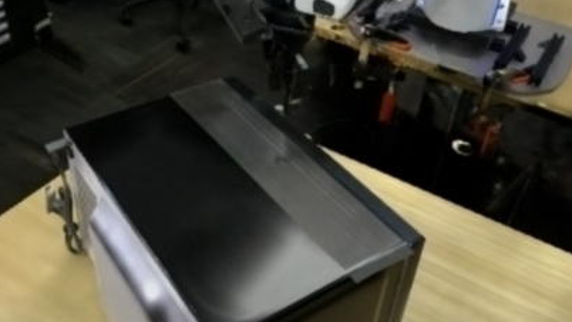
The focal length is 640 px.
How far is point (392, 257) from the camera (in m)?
0.756
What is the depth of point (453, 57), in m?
1.289
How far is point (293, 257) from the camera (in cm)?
74.5
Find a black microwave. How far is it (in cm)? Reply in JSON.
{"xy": [222, 284], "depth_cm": 70.8}
